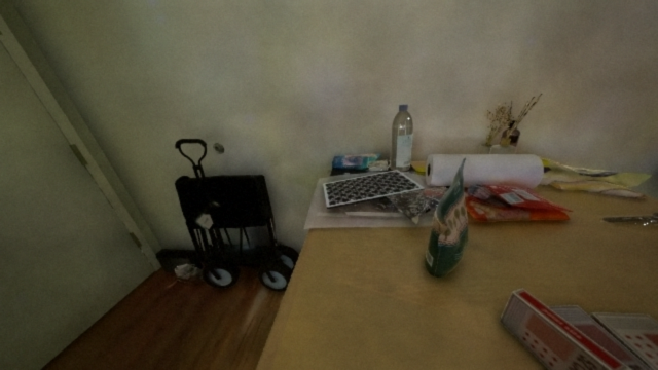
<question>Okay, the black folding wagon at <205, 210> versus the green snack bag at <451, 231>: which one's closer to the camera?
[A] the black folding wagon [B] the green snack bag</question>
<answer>[B] the green snack bag</answer>
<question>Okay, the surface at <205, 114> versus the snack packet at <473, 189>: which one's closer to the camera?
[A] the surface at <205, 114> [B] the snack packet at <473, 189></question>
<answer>[B] the snack packet at <473, 189></answer>
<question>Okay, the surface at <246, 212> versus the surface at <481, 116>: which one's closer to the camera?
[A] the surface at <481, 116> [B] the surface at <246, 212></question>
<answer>[A] the surface at <481, 116></answer>
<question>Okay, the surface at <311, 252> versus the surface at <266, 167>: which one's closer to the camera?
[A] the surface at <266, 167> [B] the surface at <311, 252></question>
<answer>[B] the surface at <311, 252></answer>
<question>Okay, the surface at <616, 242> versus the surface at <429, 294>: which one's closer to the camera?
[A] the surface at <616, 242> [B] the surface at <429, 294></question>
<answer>[B] the surface at <429, 294></answer>
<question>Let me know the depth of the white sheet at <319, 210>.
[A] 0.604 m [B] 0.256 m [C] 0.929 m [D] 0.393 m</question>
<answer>[A] 0.604 m</answer>
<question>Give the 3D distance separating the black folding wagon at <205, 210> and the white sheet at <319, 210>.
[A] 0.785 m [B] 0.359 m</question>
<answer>[A] 0.785 m</answer>
